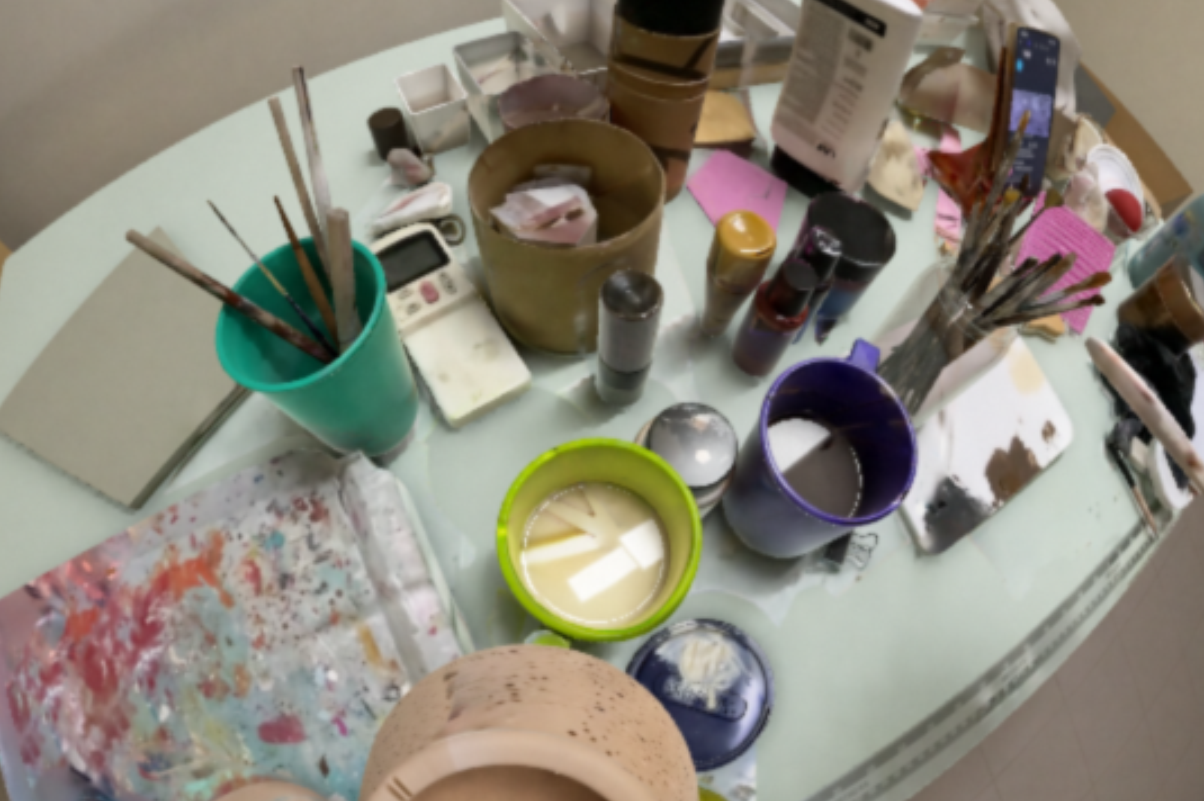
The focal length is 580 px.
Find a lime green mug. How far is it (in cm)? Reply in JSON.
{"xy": [604, 527], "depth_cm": 29.1}
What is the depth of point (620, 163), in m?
0.33
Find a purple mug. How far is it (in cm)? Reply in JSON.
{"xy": [831, 466], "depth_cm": 29.9}
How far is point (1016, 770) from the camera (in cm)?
92.4
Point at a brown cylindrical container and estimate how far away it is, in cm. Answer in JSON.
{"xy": [554, 304], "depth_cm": 31.8}
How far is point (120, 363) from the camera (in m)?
0.36
